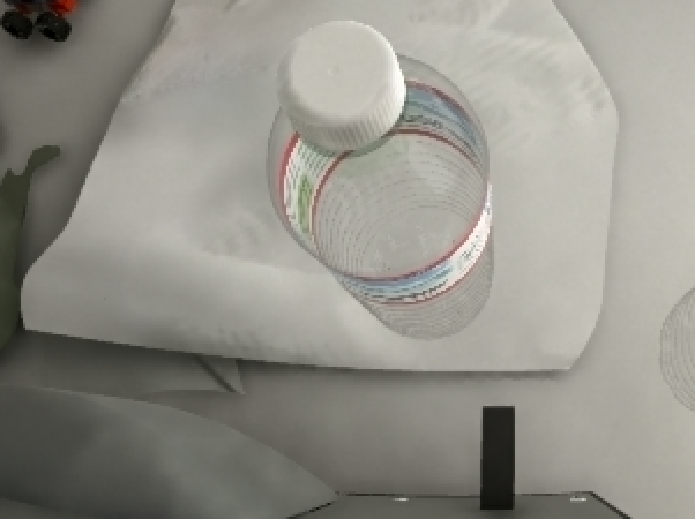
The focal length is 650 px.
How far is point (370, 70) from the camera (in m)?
0.13
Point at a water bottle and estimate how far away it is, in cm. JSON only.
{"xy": [430, 201], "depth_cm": 15.4}
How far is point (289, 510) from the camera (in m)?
0.19
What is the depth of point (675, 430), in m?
0.25
